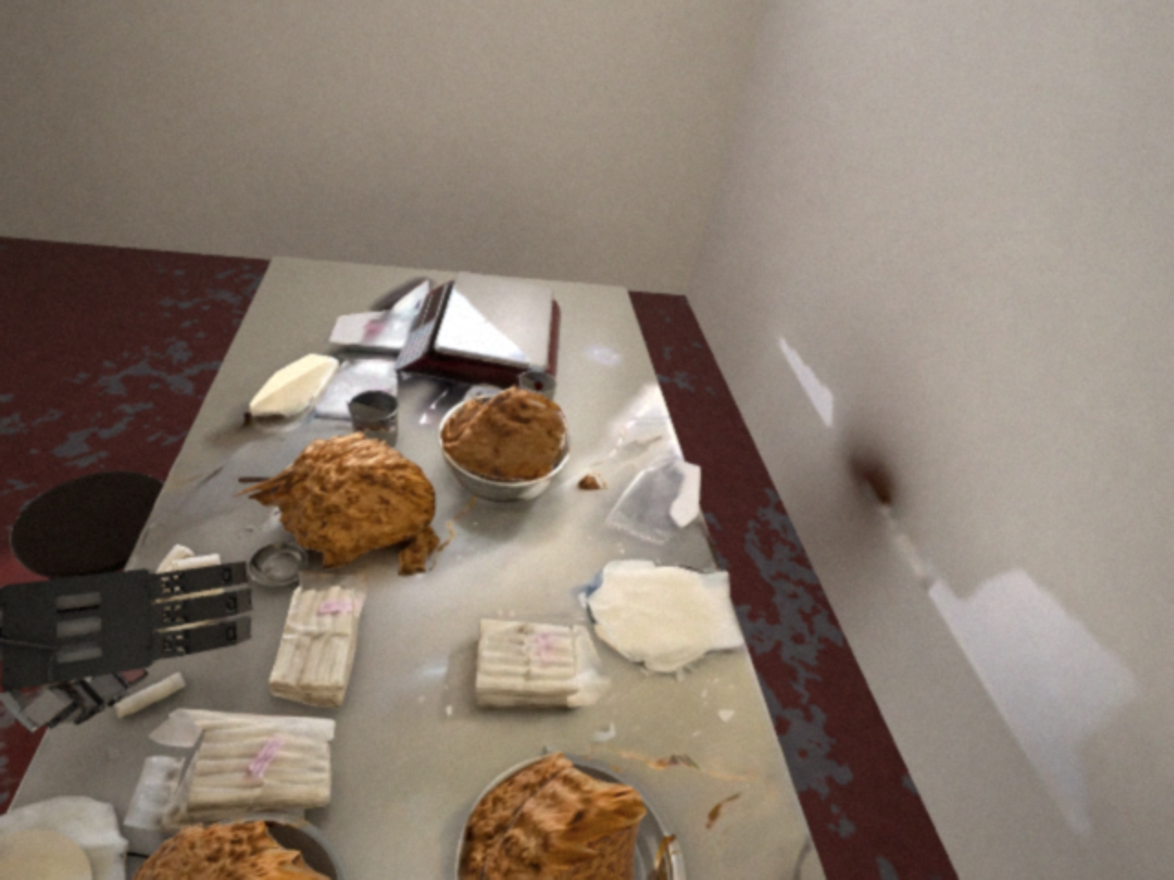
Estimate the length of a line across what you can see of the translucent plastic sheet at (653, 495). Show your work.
Real size ≈ 13.7 cm
Endpoints: (633, 480), (689, 522)
Apparent size = sqrt((689 - 633)^2 + (522 - 480)^2) = 70 px
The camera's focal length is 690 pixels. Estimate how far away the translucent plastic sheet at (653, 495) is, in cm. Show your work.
Distance = focal length * real size / apparent size = 690 * 13.7 / 70 = 135.0 cm
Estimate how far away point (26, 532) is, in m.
1.42
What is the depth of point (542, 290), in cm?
165.9
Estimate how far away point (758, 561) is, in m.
2.39
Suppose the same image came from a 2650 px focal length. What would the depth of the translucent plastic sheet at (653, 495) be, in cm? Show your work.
Distance = focal length * real size / apparent size = 2650 * 13.7 / 70 = 518.6 cm
